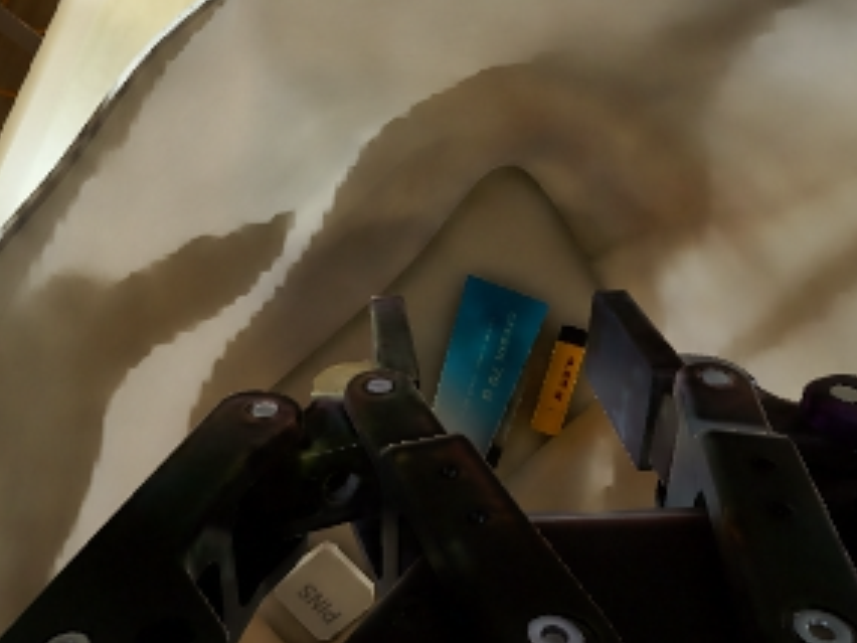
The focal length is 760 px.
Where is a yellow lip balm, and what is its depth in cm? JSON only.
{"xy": [568, 354], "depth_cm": 42.4}
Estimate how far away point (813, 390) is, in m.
0.121
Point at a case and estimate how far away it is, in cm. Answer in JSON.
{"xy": [312, 602], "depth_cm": 41.0}
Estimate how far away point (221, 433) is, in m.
0.112
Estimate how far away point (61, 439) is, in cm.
17.7
